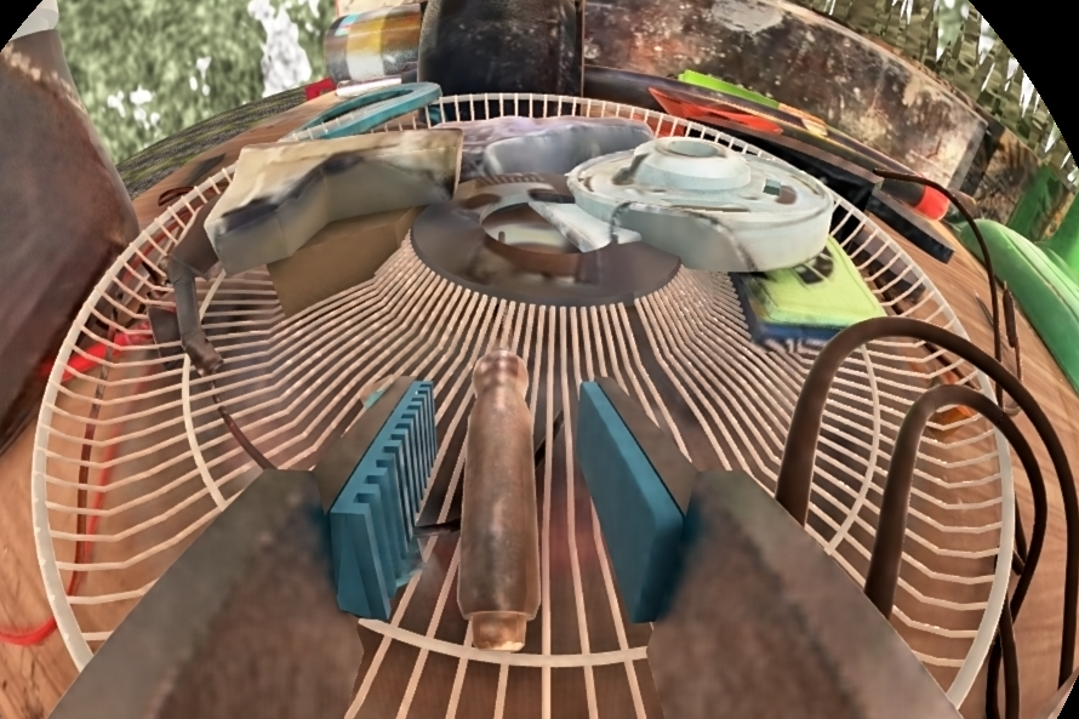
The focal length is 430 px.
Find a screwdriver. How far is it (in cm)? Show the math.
Location: (504, 471)
Opposite edges: (464, 478), (534, 478)
Span in pixels = 534 - 464 = 70 px
True span ≈ 1.4 cm
Depth = focal length * true span / span in pixels = 430 * 1.4 / 70 = 8.6 cm
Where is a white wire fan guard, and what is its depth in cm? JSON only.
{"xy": [548, 277], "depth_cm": 11.2}
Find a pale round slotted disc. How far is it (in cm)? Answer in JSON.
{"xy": [684, 197], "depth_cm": 12.8}
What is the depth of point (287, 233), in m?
0.106
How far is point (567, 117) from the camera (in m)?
0.186
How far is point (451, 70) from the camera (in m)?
0.239
